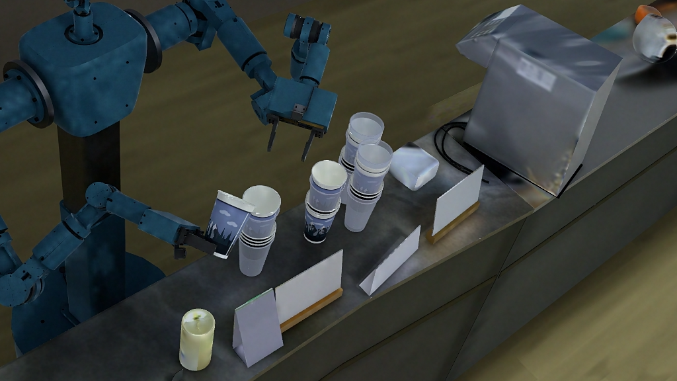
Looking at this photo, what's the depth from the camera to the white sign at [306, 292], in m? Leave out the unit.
2.11

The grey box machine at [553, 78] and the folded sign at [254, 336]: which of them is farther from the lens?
grey box machine

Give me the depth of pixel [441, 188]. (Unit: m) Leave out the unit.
2.55

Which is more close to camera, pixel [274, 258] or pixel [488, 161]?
pixel [274, 258]

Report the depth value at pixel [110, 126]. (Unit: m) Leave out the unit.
2.32

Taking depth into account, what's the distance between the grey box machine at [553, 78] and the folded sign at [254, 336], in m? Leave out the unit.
1.07

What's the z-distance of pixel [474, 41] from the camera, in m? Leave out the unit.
2.45

